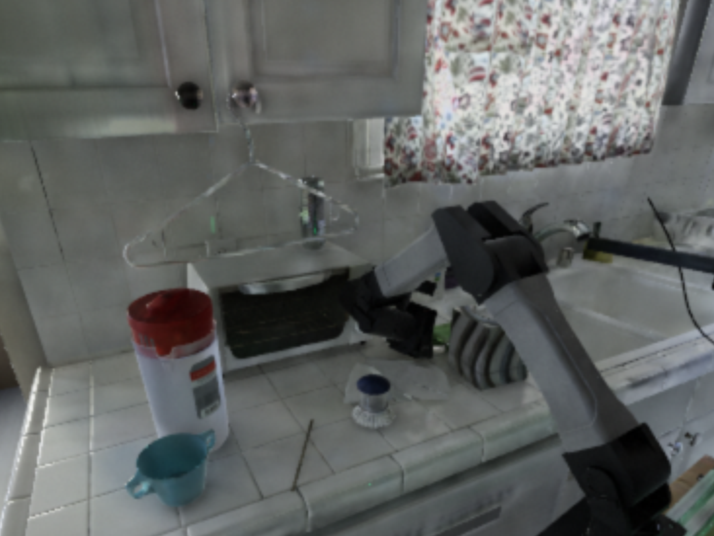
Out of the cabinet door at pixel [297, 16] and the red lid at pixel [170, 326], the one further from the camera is the cabinet door.
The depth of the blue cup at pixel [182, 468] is 62.6 cm.
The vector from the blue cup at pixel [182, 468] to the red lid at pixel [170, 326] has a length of 22.7 cm.
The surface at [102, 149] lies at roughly 90.2 cm from the camera.
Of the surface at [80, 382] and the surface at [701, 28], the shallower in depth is the surface at [80, 382].
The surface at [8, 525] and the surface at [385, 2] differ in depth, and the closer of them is the surface at [8, 525].
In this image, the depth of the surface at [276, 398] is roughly 82.7 cm.
